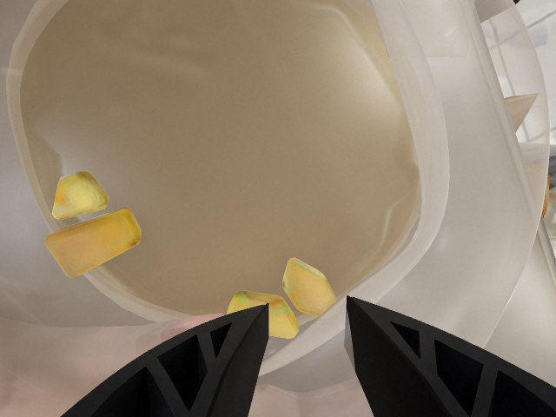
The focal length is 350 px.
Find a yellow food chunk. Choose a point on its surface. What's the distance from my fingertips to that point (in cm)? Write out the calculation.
Where the fingertips would meet: pixel (306, 320), depth ≈ 9.8 cm
Yellow food chunk: pixel (319, 290), depth ≈ 12.7 cm
Ahead = object depth - fingertip depth = 12.7 - 9.8 = 2.9 cm
Right of the fingertips ≈ 0.7 cm
Down from the fingertips ≈ -0.2 cm
Straight-line distance = √(ahead² + right² + down²) = √(2.9² + 0.7² + (-0.2)²) = 3.0 cm
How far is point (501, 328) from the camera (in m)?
0.16
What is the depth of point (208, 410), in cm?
5.0
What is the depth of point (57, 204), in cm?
11.2
